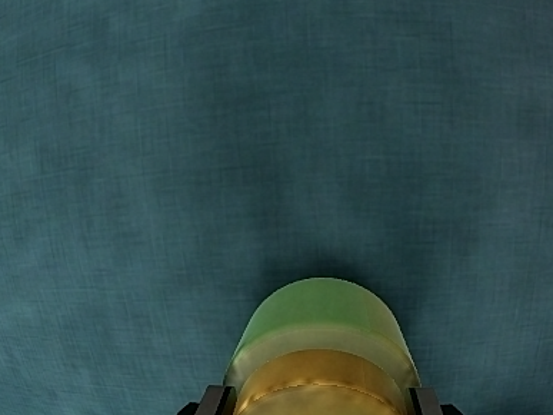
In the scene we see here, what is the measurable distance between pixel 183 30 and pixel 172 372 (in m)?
0.132

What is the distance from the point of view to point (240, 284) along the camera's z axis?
0.481 ft

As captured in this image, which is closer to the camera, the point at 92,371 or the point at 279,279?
the point at 279,279

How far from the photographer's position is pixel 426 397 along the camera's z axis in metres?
0.088

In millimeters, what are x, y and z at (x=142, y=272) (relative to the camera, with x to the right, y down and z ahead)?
(-52, 24, 151)

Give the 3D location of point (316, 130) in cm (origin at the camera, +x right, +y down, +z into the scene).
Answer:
(1.3, -2.5, 13.3)

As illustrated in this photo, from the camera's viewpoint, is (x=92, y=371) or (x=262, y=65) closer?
(x=262, y=65)

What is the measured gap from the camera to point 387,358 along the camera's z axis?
0.317ft

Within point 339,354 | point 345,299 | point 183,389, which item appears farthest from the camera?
point 183,389

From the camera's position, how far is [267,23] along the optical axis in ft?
0.420

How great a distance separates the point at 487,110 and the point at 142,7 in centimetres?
12.5

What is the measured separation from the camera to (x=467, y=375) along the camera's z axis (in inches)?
5.60

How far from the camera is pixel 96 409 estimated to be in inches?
6.68

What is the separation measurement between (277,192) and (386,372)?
0.069 m

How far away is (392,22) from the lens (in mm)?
123

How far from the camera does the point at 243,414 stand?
3.37 inches

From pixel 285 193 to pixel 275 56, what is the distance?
4.6cm
